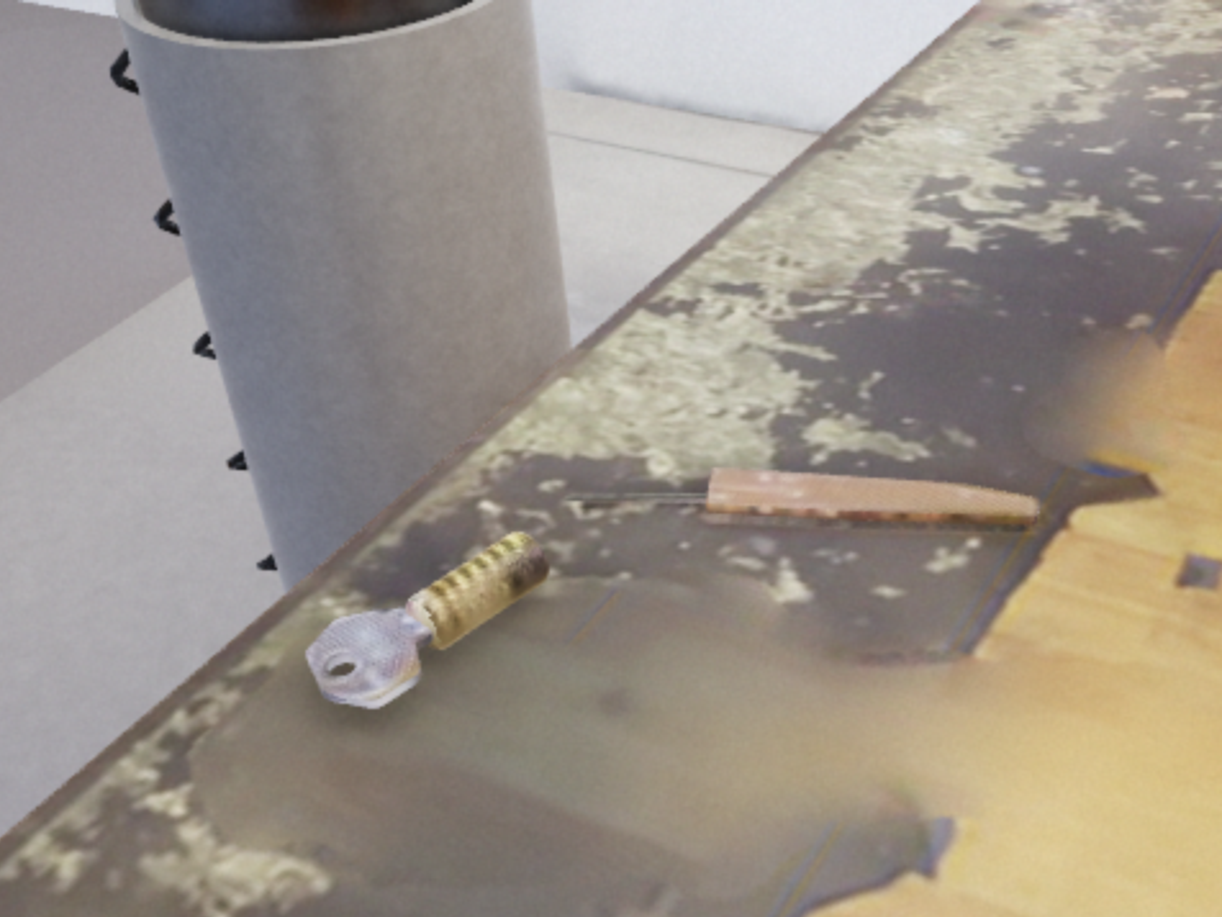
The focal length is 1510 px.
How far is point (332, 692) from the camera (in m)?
0.29
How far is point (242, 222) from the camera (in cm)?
65.5
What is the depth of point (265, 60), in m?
0.60
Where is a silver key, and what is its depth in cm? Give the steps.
Pixel: (386, 663)
Edge pixels: (318, 683), (549, 567)
Apparent span = √((549 − 318)² + (683 − 567)²) = 258 px
Real span ≈ 5.2 cm
Distance from the camera = focal length × real span ÷ apparent span = 1510 × 5.2 ÷ 258 = 30.4 cm
